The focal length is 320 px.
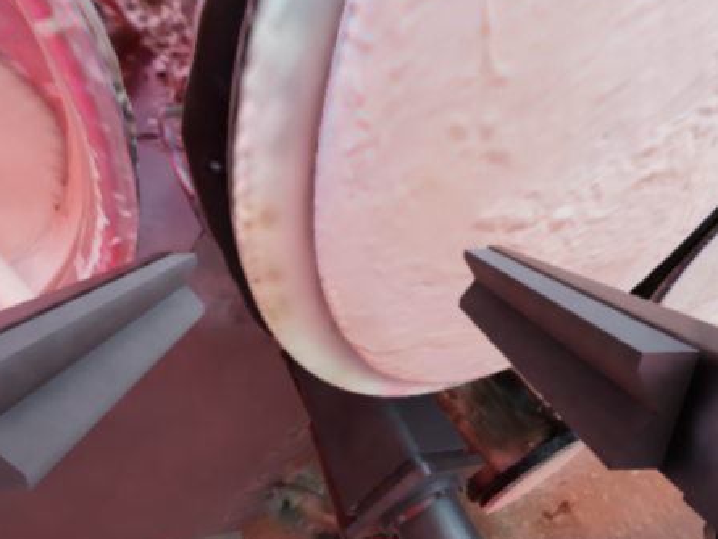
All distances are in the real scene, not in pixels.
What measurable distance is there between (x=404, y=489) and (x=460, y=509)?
92 mm

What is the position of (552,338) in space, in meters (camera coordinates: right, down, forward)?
(0.039, 0.014, 0.066)

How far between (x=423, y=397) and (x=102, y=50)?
588 millimetres

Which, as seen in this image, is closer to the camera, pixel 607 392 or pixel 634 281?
pixel 607 392

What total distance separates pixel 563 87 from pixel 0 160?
42.3 cm

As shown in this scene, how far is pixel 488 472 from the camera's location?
952 mm

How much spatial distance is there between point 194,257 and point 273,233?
40 mm

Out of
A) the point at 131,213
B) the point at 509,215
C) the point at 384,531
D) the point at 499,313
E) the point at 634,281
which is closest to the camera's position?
the point at 499,313

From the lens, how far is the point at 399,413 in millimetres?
458

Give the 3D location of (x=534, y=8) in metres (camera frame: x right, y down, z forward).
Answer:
(0.059, -0.088, 0.112)

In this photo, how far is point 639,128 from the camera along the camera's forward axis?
16.7cm

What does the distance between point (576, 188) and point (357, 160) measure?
12.9 centimetres

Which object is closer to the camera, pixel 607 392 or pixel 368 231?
pixel 607 392

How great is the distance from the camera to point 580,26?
12.1 cm

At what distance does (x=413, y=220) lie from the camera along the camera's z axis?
0.476 ft

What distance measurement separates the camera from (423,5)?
9.8 cm

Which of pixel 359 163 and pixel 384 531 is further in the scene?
pixel 384 531

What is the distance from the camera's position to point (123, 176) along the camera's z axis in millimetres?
205

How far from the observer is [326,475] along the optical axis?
3.538 ft

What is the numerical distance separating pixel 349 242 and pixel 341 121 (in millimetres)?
49

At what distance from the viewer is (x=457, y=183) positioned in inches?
5.60

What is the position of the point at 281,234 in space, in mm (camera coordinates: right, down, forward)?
(-32, -14, 132)

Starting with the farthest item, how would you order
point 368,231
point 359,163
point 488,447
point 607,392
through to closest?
point 488,447 → point 368,231 → point 359,163 → point 607,392
